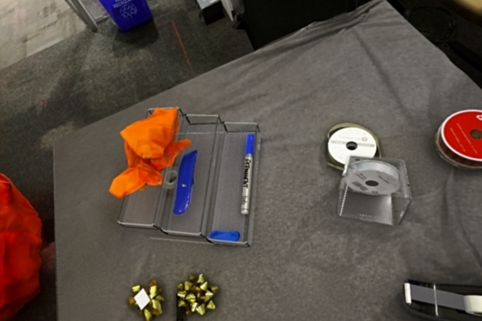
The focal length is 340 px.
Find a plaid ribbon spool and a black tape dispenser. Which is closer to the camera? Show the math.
Plaid ribbon spool: pixel (457, 132), depth ≈ 56.2 cm
Black tape dispenser: pixel (432, 301), depth ≈ 45.3 cm
Depths: 45.3 < 56.2
Closer: black tape dispenser
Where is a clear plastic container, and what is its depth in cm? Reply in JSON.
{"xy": [357, 178], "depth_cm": 52.7}
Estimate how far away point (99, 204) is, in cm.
76.6
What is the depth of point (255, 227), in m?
0.634
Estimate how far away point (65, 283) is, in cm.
69.5
